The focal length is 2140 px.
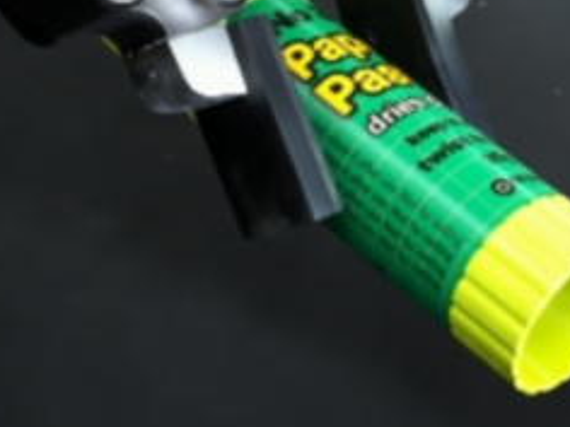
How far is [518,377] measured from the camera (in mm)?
349

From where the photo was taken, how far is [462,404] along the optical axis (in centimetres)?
39.6

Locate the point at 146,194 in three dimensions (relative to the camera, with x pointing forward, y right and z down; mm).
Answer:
(433, -28, -4)

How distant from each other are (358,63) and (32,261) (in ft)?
0.258

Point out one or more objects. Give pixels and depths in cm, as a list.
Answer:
- green glue stick [498, 223]: 34.9 cm

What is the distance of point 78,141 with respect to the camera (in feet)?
1.458

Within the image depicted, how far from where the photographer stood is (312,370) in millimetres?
397

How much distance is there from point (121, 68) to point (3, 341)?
9.5 centimetres

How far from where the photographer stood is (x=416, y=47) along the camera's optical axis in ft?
1.262

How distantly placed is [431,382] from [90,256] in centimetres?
7.0

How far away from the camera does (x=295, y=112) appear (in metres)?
0.362

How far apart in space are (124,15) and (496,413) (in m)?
0.104

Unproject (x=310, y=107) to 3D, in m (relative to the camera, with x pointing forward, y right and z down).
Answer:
(0.371, 0.004, -0.018)

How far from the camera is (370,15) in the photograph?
15.43 inches

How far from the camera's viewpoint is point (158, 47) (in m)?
0.358
